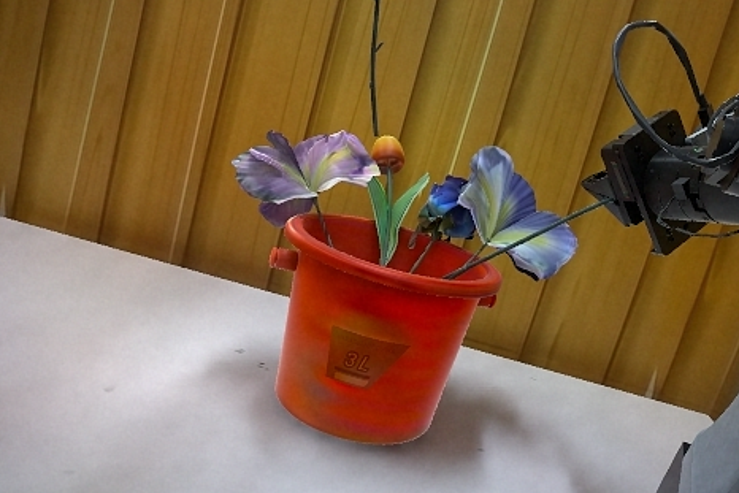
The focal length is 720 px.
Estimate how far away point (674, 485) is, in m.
0.34
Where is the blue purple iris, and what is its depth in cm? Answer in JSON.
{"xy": [495, 181], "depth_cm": 69.5}
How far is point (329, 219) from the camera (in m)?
0.69
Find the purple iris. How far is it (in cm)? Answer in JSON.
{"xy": [259, 170], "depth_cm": 65.5}
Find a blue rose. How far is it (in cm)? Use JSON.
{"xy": [444, 210], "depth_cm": 71.2}
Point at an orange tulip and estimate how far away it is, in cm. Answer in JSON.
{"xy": [392, 151], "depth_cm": 76.1}
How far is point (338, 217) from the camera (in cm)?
70.4
